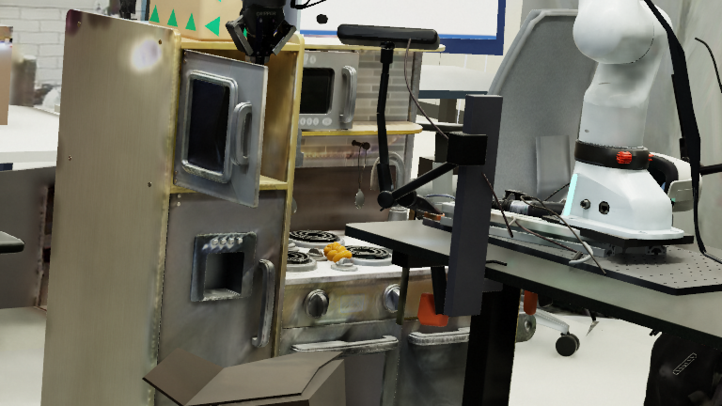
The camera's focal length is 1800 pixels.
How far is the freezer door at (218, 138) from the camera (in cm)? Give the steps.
Actual size ≈ 23.9 cm
Edge pixels: (214, 196), (225, 57)
Apparent size = √((225 - 214)² + (196 - 57)²) = 139 px
Distance from the camera = focal length × actual size / apparent size = 1800 × 23.9 / 139 = 309.5 cm
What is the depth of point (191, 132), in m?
3.134
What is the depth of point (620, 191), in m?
3.040
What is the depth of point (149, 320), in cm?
321.8
